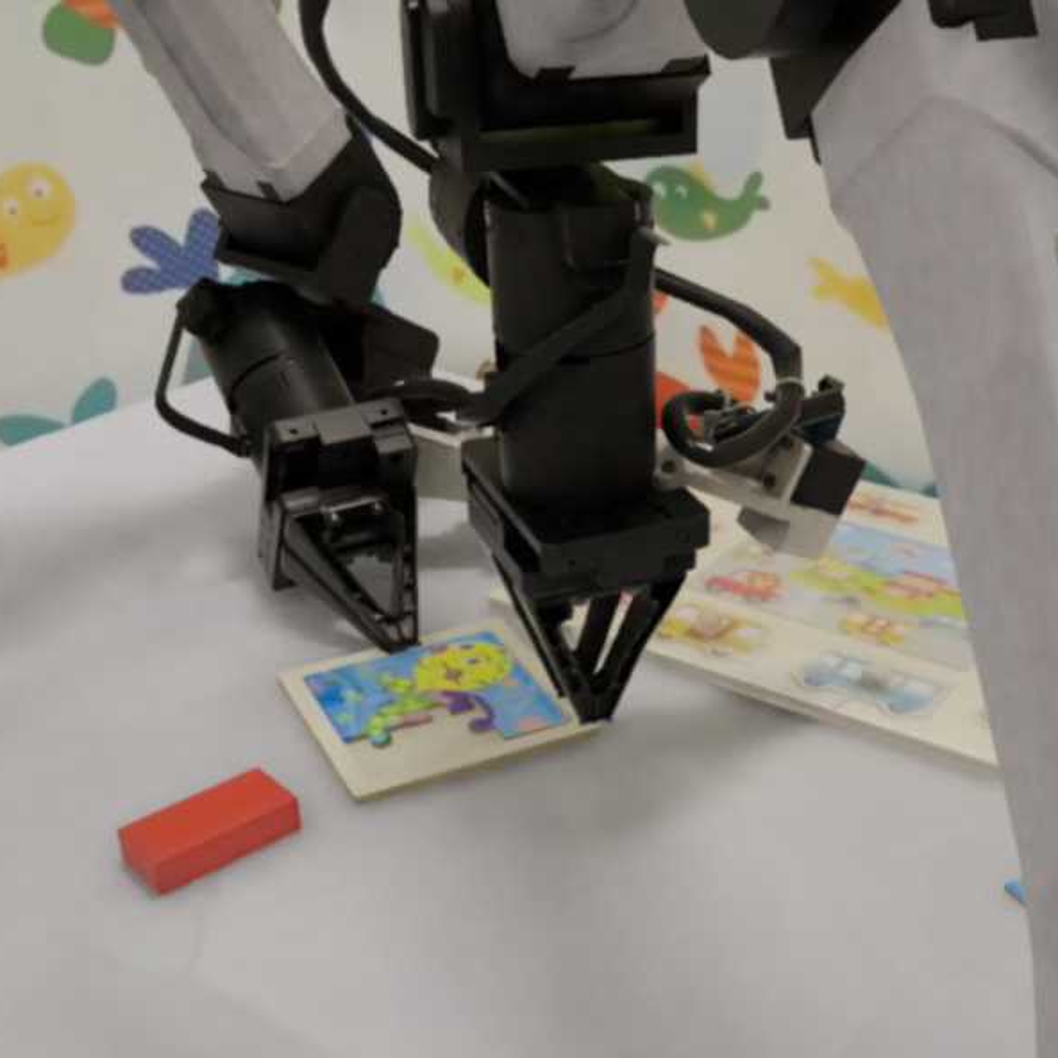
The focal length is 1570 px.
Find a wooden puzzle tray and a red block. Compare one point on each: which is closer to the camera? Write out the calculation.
Wooden puzzle tray: pixel (431, 744), depth ≈ 65.3 cm
Red block: pixel (272, 814), depth ≈ 59.3 cm
Depths: 59.3 < 65.3
Closer: red block
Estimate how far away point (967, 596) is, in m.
0.271
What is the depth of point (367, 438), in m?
0.711
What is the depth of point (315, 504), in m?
0.717
